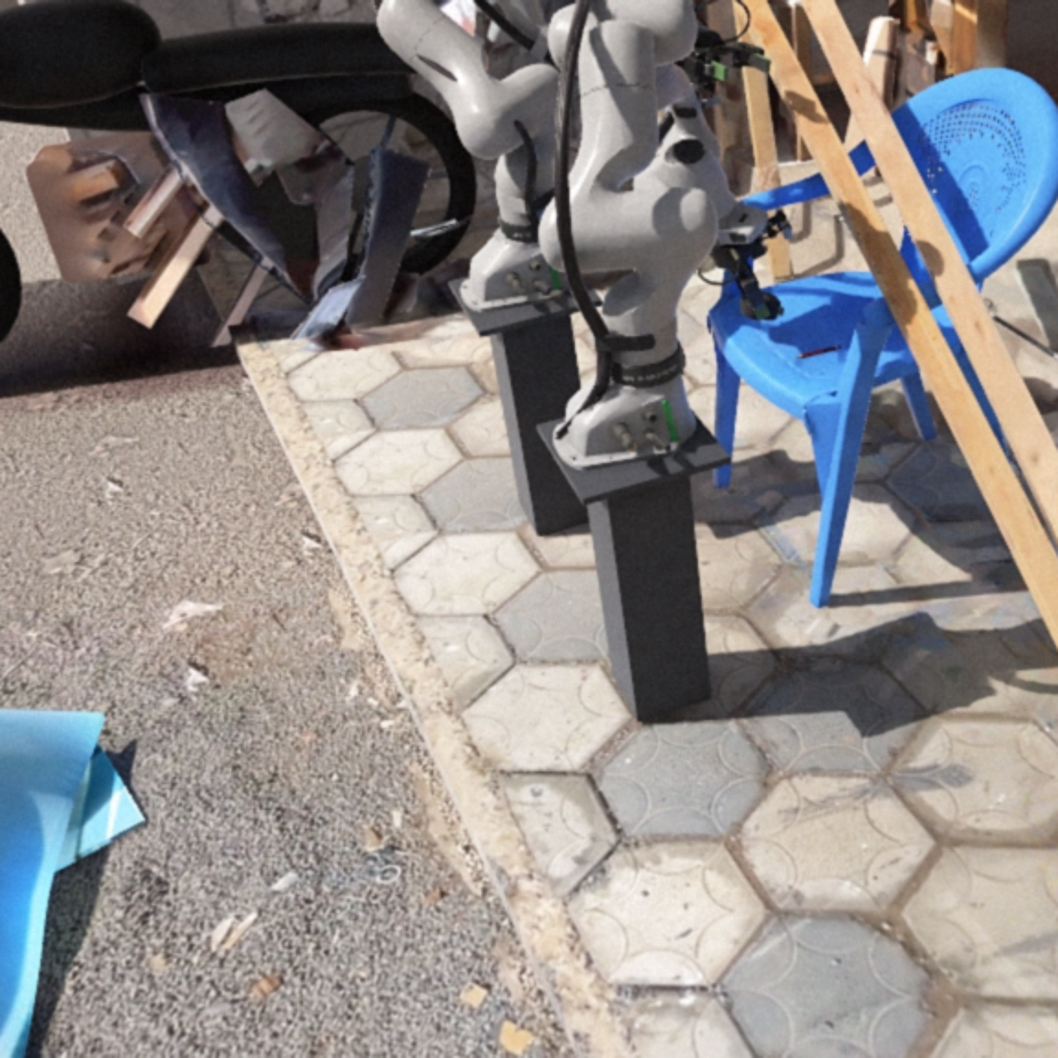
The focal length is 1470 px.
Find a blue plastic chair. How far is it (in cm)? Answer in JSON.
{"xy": [744, 344], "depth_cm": 268.3}
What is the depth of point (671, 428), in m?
2.228
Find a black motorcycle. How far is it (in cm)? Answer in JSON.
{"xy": [217, 153], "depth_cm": 374.1}
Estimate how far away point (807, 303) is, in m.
2.784
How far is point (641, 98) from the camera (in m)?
2.074
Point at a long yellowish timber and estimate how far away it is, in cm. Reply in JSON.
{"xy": [757, 79], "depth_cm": 367.8}
